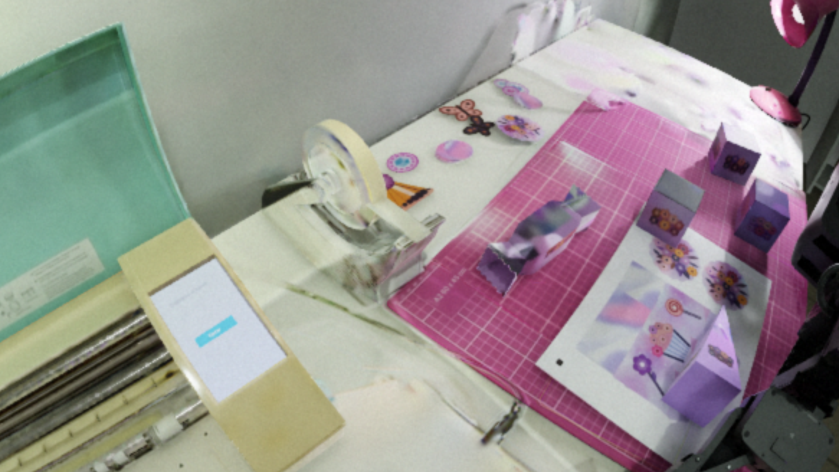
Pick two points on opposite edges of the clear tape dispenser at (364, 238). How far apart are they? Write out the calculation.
Actual span ≈ 19.5 cm
Edge pixels: (263, 192), (423, 265)
Span in the image = √((423 - 263)² + (265 - 192)²) = 176 px
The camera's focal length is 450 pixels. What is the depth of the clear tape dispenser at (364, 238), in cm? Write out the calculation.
Distance from the camera = focal length × actual span / span in the image = 450 × 19.5 / 176 = 49.9 cm
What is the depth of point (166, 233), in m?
0.34
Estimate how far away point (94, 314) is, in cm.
29.7
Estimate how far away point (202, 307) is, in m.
0.30
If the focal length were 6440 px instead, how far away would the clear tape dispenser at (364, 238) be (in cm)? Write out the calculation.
Distance from the camera = focal length × actual span / span in the image = 6440 × 19.5 / 176 = 713.5 cm
